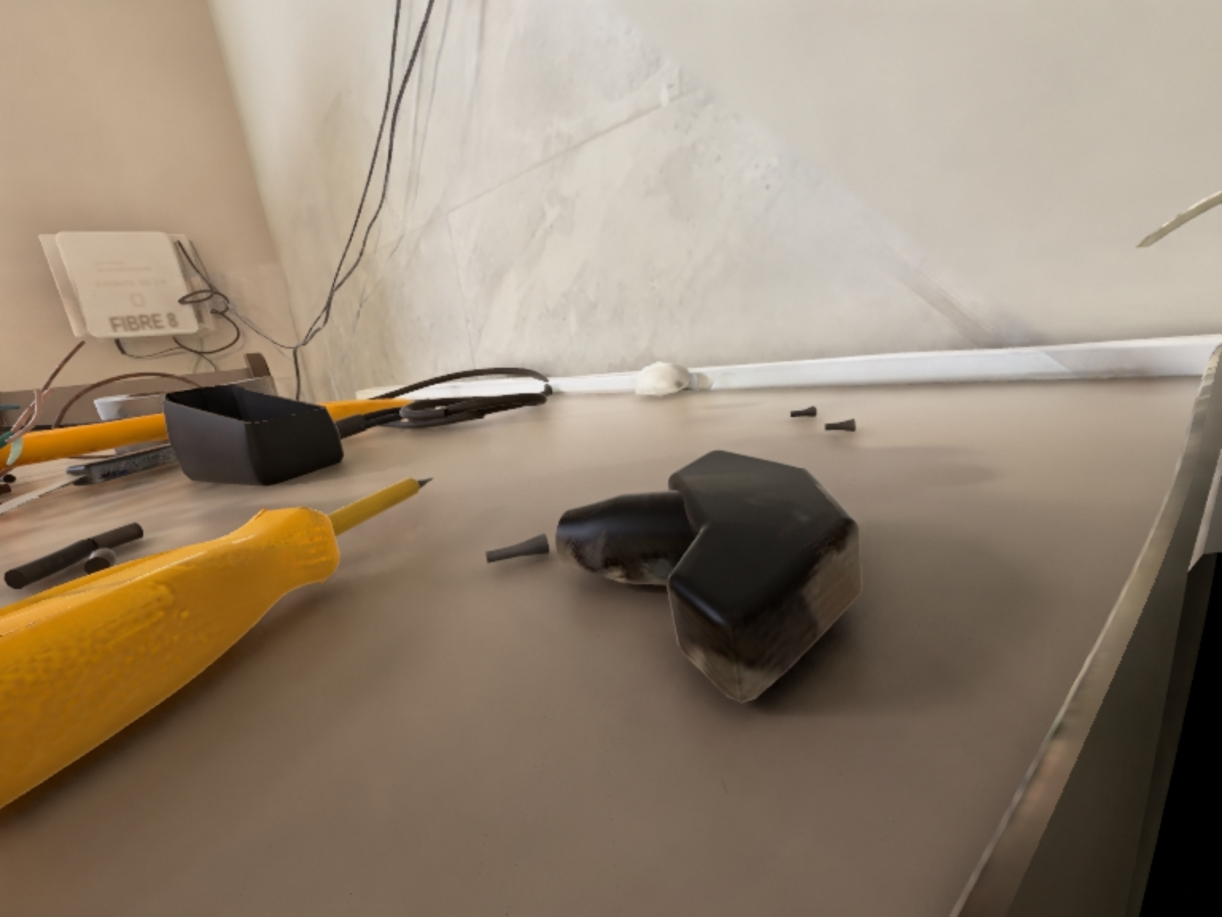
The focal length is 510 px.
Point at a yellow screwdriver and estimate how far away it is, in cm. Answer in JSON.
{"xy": [70, 659], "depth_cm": 6.2}
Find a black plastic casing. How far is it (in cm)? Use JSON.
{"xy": [225, 451], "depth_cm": 22.5}
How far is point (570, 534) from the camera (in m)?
0.091
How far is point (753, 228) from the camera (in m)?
0.318
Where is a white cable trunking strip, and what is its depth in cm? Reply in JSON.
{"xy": [1146, 360], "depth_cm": 19.2}
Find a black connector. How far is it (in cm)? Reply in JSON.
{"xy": [758, 527], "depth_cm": 6.8}
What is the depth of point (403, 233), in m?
0.589
